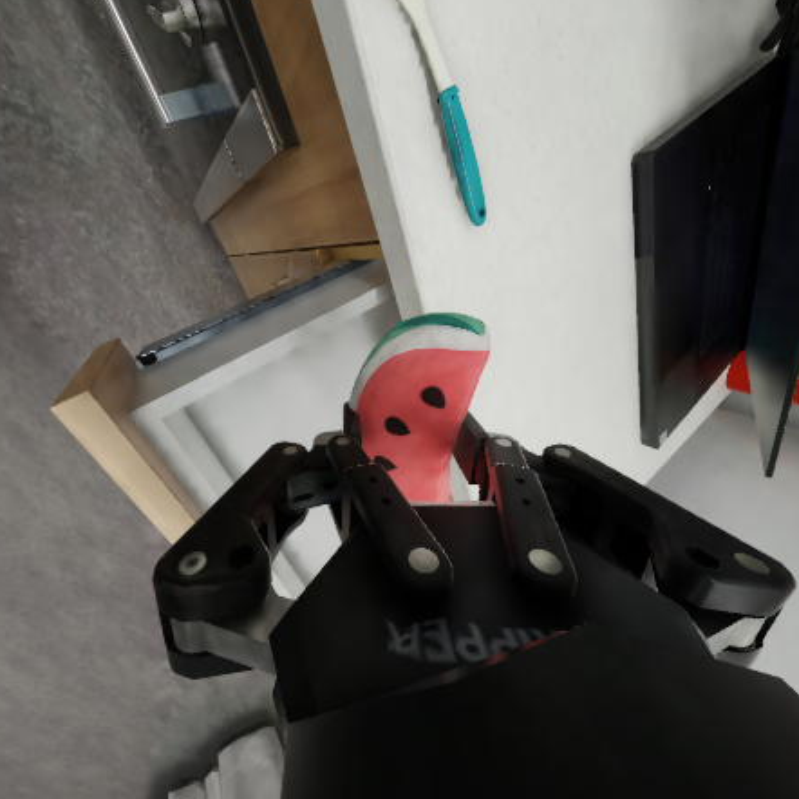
pointing at the oven door seen at (188, 116): required horizontal and vertical move
Roughly is fine. Spell it out.
nineteen centimetres left / twenty-two centimetres up

In gripper-forward terms, how far away is the oven knob seen at (170, 17) from the tips? Roughly is fine. Spell it out.
seventeen centimetres

So is the oven knob seen at (170, 17) left of the fingers, or right of them?
left

The oven knob seen at (170, 17) relative to the end effector axis, up/down, as seen from the wrist camera? Roughly is fine. Spell it out.
twenty-five centimetres up

